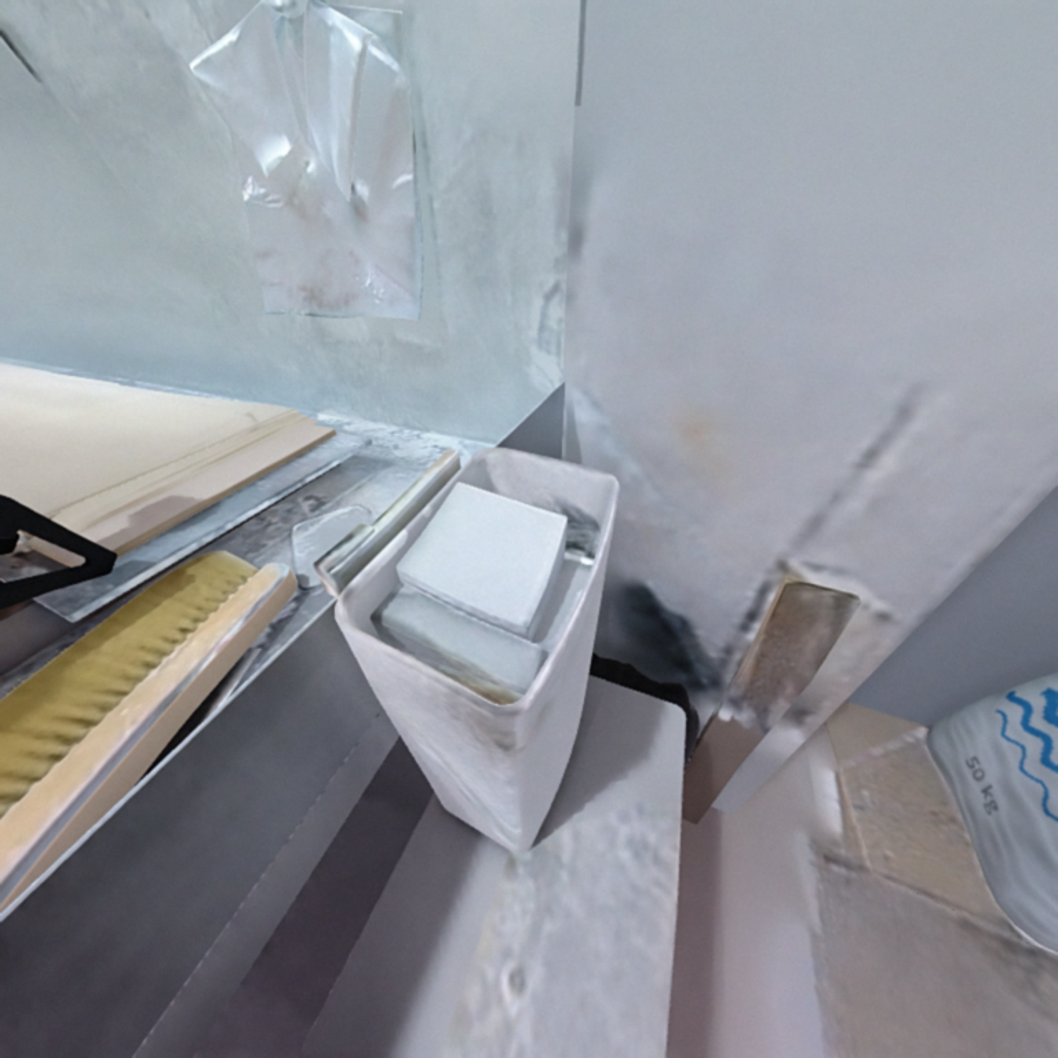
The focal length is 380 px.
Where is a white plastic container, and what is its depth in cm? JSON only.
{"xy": [496, 752], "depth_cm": 16.2}
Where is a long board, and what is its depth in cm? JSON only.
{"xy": [168, 544], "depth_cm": 28.5}
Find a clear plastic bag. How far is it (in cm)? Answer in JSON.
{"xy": [291, 68], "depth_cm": 33.2}
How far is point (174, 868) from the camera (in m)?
0.130
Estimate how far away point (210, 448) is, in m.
0.378
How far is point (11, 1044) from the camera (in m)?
0.100
